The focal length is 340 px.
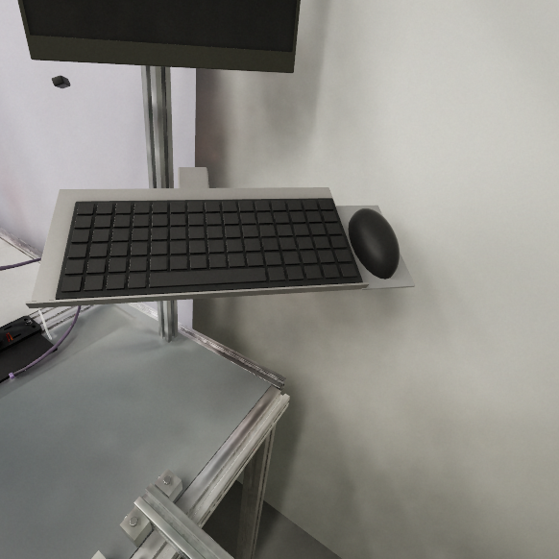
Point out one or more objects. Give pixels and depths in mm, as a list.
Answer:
- computer keyboard [221,249]: 406 mm

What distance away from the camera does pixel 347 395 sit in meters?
0.769

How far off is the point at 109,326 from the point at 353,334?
52.2 centimetres

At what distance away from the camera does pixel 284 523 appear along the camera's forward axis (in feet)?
3.726

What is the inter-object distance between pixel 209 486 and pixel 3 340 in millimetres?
503

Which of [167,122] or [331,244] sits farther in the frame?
[167,122]

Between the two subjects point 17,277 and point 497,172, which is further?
point 17,277

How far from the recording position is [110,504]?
1.487 ft

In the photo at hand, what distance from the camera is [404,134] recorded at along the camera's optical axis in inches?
19.13

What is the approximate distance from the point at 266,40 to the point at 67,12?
213 mm

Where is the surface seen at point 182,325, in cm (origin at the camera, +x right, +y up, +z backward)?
(-22.4, -10.3, -75.7)

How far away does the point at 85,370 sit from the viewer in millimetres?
617

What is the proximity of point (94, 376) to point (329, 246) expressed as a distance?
50.0 centimetres

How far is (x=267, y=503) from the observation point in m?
1.175

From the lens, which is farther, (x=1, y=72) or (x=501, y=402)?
(x=1, y=72)

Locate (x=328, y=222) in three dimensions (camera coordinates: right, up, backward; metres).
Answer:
(0.065, 0.079, -0.466)

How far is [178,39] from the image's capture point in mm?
354

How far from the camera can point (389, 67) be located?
457 mm
